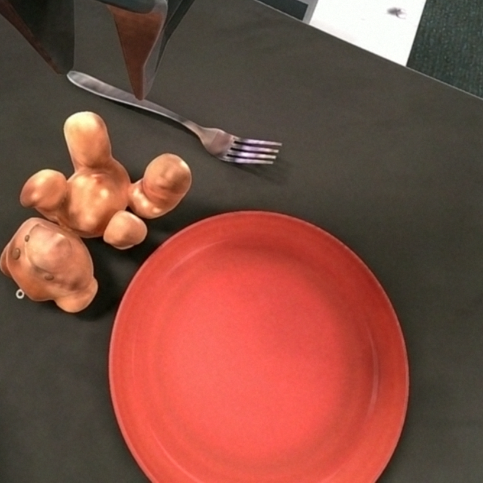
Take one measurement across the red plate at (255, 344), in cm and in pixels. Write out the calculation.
Actual size: about 18.6 cm
Edge pixels: (110, 347), (405, 347)
Apparent size = 405 - 110 = 295 px
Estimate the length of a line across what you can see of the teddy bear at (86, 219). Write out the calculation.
Actual size: about 7.1 cm
Edge pixels: (27, 181), (129, 247)
Apparent size = sqrt((129 - 27)^2 + (247 - 181)^2) = 121 px
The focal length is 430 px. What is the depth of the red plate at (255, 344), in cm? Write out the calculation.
Depth = focal length * actual size / apparent size = 430 * 18.6 / 295 = 27.1 cm
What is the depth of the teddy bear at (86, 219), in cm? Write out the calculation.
Depth = focal length * actual size / apparent size = 430 * 7.1 / 121 = 25.2 cm
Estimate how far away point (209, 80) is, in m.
0.375
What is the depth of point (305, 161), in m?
0.352
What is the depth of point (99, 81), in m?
0.354
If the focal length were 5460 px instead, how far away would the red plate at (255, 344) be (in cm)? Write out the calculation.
Depth = focal length * actual size / apparent size = 5460 * 18.6 / 295 = 344.3 cm
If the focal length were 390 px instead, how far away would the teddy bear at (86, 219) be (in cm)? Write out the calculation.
Depth = focal length * actual size / apparent size = 390 * 7.1 / 121 = 22.9 cm
